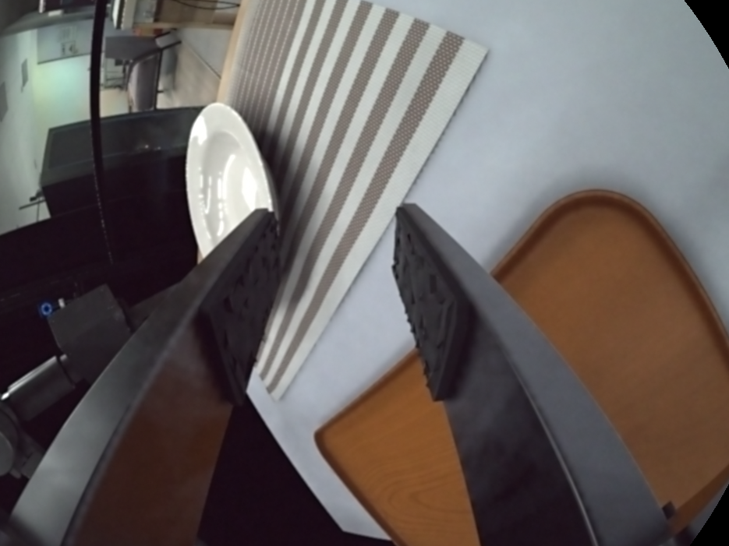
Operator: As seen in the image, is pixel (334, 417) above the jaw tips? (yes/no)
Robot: No
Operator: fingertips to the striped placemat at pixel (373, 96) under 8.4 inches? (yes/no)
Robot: Yes
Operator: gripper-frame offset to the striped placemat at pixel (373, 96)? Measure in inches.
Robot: Right: 0.8 inches, up: 2.1 inches, forward: 4.1 inches
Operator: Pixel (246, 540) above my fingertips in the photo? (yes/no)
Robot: No
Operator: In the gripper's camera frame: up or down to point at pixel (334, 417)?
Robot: Down
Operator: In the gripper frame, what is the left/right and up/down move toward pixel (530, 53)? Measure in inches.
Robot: Right: 3.3 inches, up: 3.1 inches
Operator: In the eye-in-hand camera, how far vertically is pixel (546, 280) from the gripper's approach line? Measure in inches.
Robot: Down: 0.9 inches
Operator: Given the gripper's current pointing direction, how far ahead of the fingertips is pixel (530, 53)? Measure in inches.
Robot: 1.6 inches
